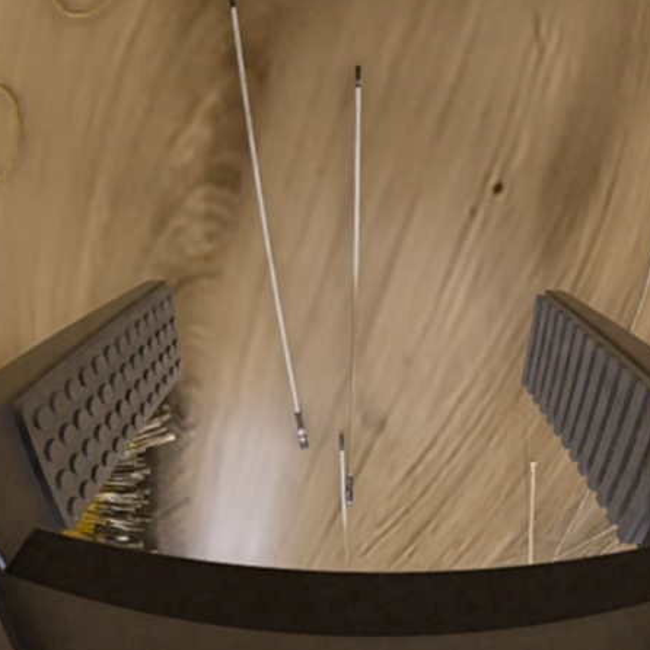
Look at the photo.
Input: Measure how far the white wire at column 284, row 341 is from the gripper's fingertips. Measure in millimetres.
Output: 25 millimeters.
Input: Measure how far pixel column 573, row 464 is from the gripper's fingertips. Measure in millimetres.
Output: 100 millimeters.
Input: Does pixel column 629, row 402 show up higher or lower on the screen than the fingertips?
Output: Lower.
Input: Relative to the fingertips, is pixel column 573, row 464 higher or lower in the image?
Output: Lower.
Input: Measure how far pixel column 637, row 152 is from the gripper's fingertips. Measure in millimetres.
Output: 95 millimeters.
